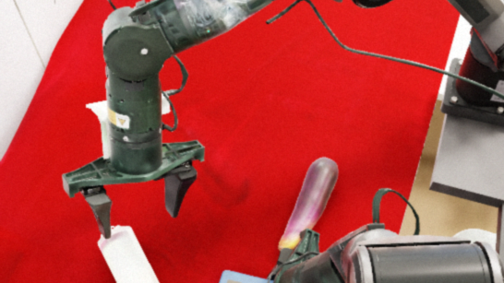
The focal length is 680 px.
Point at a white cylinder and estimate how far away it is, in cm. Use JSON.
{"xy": [131, 275], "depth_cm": 86.8}
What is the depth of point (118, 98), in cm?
69.5
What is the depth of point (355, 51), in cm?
70.4
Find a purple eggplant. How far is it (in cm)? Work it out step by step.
Pixel: (311, 196)
Edge pixels: (296, 201), (323, 211)
Size in pixels = √((323 - 296)² + (211 - 201)²) = 29 px
Actual size ≈ 4.0 cm
Depth = focal length · actual size / size in pixels = 680 · 4.0 / 29 = 93.8 cm
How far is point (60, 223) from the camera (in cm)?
94.7
